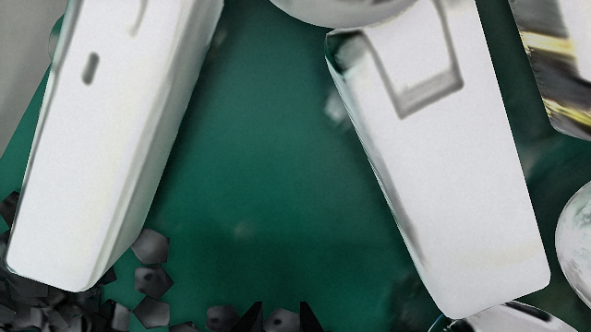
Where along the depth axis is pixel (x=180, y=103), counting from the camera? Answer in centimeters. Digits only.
10.3
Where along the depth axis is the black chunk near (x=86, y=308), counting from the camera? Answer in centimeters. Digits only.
13.8
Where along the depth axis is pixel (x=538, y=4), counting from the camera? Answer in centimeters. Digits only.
9.0
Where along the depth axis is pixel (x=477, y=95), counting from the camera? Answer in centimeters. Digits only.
8.4
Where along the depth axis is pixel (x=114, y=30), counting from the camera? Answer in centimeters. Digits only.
7.2
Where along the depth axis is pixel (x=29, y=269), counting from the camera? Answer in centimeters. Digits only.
8.9
